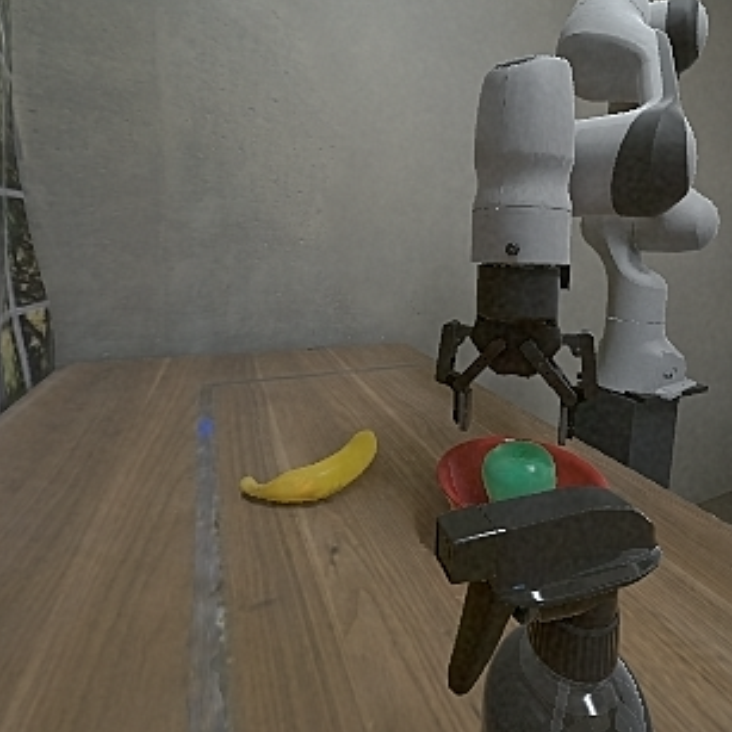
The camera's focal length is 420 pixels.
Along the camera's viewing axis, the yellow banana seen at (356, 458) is 50.4 centimeters out.
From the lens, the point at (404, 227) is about 109.0 centimeters away.
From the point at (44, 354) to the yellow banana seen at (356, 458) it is 71.6 centimeters.
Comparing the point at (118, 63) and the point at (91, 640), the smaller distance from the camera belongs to the point at (91, 640).
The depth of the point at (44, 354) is 91.7 centimeters.
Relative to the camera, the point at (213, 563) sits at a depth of 41.2 centimeters.
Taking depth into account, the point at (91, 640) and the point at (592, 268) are 147.1 centimeters apart.
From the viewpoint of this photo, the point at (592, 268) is 131.3 centimeters away.
